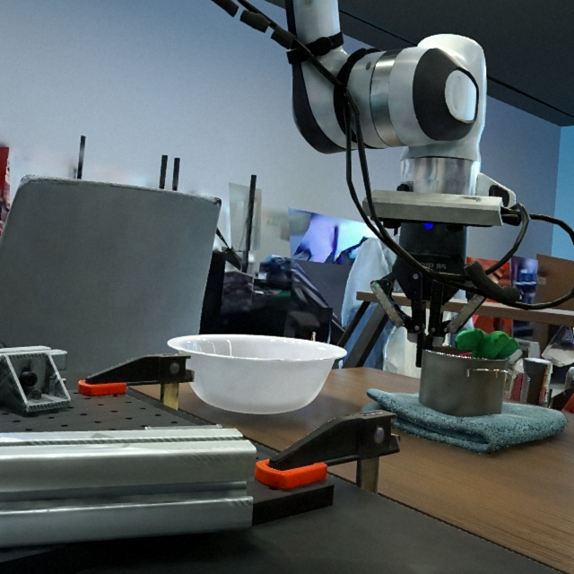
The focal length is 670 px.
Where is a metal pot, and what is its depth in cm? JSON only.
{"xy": [481, 395], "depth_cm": 69.0}
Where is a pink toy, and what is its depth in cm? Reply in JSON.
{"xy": [505, 348], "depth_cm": 70.2}
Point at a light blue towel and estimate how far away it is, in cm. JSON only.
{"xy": [517, 423], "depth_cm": 66.8}
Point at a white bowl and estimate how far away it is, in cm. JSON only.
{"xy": [282, 365], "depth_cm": 69.7}
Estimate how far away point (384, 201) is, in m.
0.662
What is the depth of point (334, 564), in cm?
31.5
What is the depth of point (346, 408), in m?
0.801
